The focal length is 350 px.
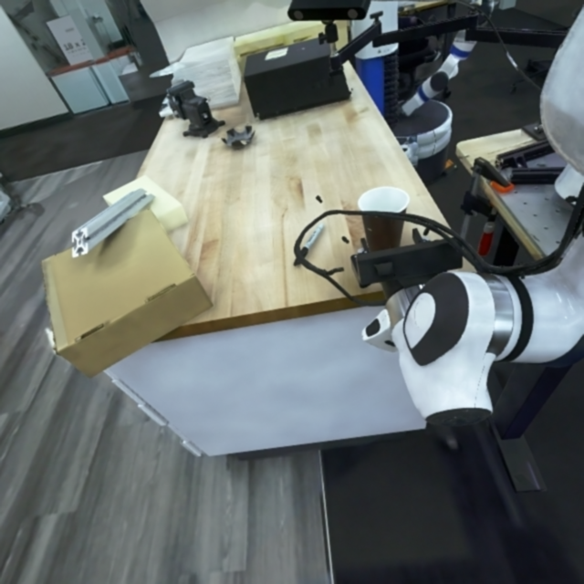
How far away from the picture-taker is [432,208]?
0.75 m

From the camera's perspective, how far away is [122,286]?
2.099 feet

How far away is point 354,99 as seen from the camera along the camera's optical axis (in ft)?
4.02

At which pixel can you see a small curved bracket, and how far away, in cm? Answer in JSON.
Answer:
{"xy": [235, 138], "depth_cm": 118.2}

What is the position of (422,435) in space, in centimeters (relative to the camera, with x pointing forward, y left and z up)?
(127.0, -47.1, -52.1)

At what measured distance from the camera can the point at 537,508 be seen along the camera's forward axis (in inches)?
41.99

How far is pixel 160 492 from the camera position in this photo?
132.2cm

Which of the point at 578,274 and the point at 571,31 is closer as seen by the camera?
the point at 571,31

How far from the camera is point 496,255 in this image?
88.0 centimetres

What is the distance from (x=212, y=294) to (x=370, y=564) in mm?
974

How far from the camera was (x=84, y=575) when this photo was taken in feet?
3.90

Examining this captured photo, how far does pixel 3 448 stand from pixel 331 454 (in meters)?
1.49

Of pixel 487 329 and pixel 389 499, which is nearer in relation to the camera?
pixel 487 329

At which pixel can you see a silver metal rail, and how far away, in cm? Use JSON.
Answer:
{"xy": [107, 224], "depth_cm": 75.3}

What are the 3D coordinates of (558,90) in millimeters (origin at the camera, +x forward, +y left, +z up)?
(220, -167, 126)

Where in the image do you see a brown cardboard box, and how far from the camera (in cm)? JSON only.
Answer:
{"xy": [123, 313], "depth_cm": 59.0}

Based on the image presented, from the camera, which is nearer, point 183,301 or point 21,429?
point 183,301

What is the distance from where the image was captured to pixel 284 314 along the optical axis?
65.7 cm

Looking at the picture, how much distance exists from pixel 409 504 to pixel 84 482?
1246 millimetres

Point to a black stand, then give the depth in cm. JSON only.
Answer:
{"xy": [202, 127], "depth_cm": 125.6}

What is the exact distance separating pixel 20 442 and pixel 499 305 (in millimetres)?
2019

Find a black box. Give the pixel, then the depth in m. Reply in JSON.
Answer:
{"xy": [294, 75], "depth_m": 1.158}
